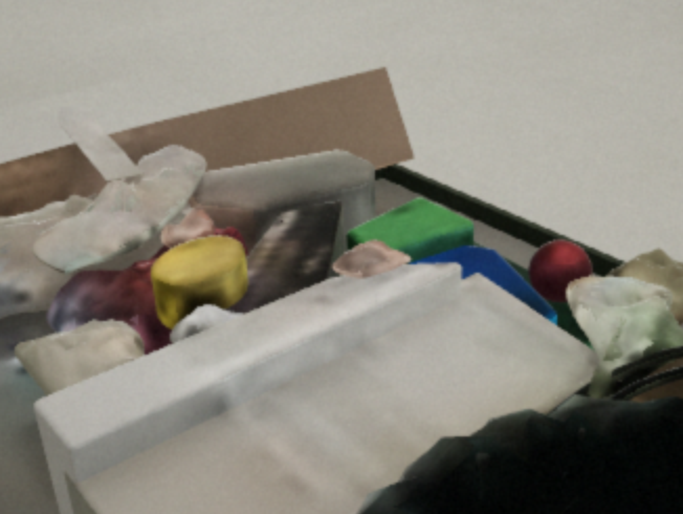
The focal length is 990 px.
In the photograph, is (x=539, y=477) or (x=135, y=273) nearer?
(x=539, y=477)

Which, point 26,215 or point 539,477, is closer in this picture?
point 539,477

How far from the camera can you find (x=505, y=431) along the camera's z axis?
27.5 centimetres

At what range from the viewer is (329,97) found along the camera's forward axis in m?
0.580

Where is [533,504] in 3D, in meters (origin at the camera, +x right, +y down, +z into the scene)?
(0.054, 0.070, 0.279)

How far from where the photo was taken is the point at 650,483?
283 mm

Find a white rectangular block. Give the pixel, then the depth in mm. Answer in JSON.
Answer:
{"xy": [86, 439], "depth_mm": 299}

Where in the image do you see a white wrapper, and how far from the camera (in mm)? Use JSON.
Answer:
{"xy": [99, 233], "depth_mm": 426}

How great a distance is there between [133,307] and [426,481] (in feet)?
0.654

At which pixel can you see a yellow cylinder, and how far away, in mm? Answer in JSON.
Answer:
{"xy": [202, 265], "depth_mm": 404}

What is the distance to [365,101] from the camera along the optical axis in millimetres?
592

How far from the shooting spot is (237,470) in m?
0.304

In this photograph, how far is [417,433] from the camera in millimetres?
315

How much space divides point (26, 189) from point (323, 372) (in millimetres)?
230

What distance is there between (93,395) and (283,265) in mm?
136

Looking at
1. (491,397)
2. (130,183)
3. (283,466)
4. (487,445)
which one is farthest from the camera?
(130,183)

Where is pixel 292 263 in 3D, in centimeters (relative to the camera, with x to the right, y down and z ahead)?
(-2.2, 0.3, 43.7)

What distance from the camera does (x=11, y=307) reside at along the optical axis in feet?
1.503

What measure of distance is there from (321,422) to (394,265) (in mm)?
79

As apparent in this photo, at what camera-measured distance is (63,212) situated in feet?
1.590
